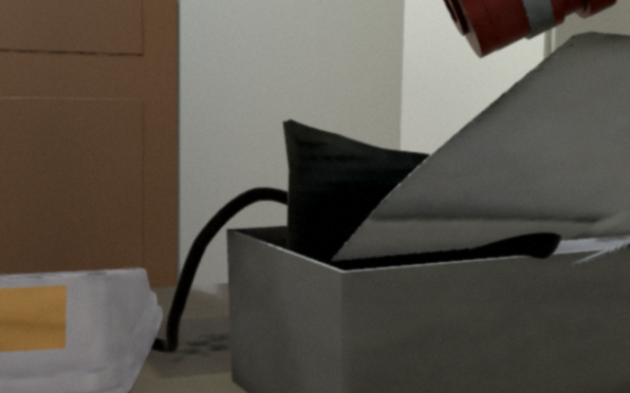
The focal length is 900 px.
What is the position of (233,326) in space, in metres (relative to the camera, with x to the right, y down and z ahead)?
(-0.037, 0.059, 0.409)

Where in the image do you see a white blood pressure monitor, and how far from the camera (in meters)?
(71, 347), 0.368 meters

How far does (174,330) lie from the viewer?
42.3 cm

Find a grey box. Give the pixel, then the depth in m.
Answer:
(485, 358), 0.349 m

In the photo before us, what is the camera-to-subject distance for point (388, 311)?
0.324 meters

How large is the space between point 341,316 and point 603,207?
0.107m

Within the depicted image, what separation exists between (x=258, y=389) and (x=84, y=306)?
0.082 m

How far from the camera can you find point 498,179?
289 millimetres

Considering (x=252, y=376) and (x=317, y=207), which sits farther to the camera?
(x=252, y=376)

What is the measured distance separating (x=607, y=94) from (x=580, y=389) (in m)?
0.174

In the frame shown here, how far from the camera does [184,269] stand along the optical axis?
0.402 metres

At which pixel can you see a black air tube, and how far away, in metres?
(181, 297), 0.409 metres

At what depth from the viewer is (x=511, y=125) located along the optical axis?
252mm

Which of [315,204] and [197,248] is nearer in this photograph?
[315,204]

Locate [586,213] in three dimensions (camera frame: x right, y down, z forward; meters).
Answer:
(0.102, 0.007, 0.338)

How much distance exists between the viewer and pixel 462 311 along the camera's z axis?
1.117ft

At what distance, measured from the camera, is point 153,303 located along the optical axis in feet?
1.539

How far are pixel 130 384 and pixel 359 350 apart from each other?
4.40 inches

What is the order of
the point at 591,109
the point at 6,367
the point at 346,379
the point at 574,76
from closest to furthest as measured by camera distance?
the point at 574,76 → the point at 591,109 → the point at 346,379 → the point at 6,367

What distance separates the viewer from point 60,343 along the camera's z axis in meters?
0.368
